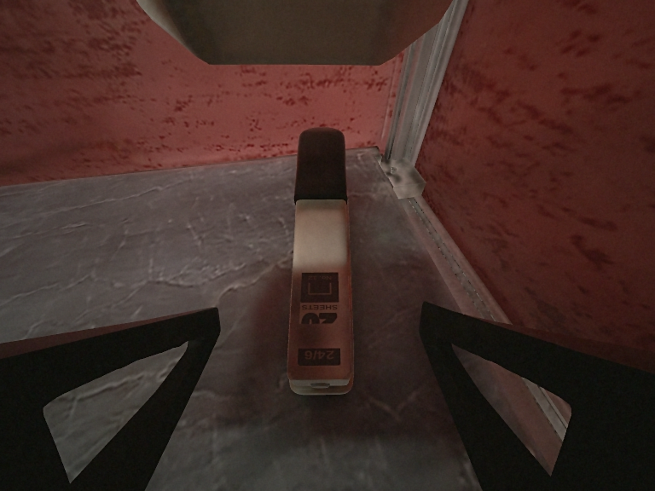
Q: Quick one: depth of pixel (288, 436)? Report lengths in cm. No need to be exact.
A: I'd say 9 centimeters.
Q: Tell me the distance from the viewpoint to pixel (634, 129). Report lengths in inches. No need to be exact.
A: I'd estimate 4 inches.
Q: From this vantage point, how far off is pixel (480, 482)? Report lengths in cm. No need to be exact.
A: 6 centimeters, roughly.
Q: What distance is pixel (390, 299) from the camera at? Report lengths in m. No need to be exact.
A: Pixel (390, 299) sits about 0.13 meters away.
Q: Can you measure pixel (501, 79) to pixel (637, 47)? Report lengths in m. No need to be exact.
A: About 0.07 meters, straight-line.
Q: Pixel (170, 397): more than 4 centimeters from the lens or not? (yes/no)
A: yes
